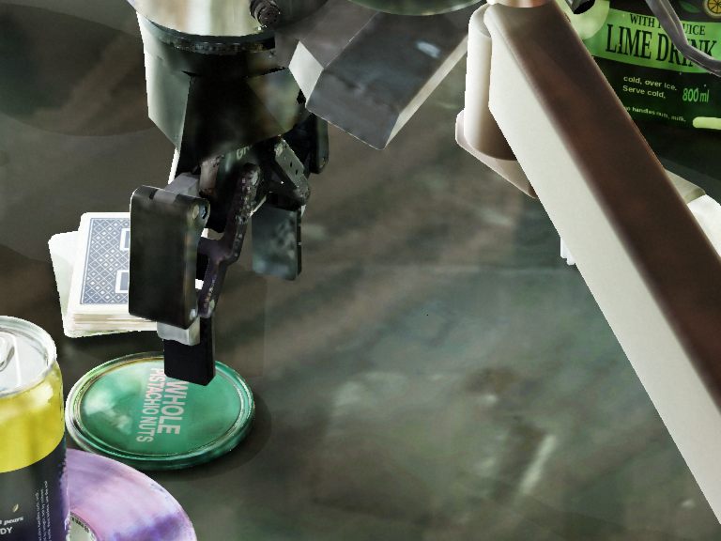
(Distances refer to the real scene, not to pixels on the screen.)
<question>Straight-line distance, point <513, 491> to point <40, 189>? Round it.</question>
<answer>Around 35 cm, point to point.</answer>
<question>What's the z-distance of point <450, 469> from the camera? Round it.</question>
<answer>Maybe 120 cm.</answer>
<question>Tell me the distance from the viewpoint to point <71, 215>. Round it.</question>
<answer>Somewhere near 138 cm.</answer>
